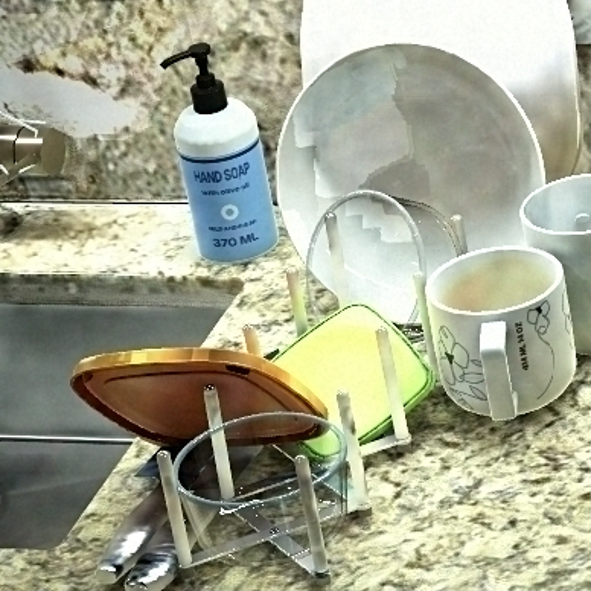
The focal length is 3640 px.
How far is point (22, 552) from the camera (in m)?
2.55
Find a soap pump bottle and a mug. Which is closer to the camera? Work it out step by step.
Soap pump bottle: pixel (230, 180), depth ≈ 285.9 cm
Mug: pixel (485, 357), depth ≈ 254.4 cm
Compare the depths: 254.4 < 285.9
Closer: mug
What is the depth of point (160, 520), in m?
2.54
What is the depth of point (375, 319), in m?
2.66
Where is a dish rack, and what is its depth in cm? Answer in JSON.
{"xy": [354, 494], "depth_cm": 254.1}
